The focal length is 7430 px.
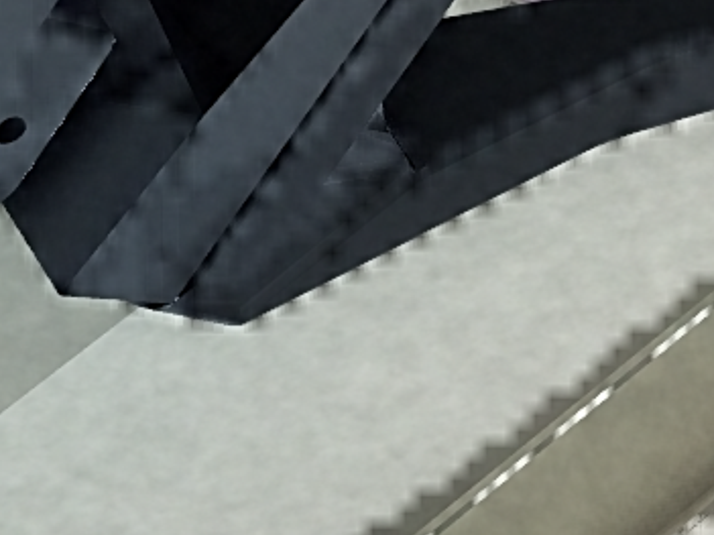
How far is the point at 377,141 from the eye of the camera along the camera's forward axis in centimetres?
54.3

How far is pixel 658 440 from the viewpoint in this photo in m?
0.617

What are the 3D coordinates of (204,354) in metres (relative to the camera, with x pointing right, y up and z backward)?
(-0.013, -0.007, -0.624)

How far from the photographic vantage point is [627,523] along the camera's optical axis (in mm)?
614

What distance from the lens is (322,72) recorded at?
52.7 cm

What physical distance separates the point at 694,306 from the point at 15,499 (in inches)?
2.35

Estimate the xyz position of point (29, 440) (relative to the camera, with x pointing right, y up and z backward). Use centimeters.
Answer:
(-2.7, -1.4, -61.8)

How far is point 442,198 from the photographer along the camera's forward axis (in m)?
0.553

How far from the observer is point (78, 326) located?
0.628m

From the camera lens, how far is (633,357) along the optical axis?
61.8 centimetres

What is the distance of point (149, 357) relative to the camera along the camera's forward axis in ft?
2.050

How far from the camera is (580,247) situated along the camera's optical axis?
631 mm

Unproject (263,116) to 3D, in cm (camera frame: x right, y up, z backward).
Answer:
(-0.7, 1.1, -52.8)
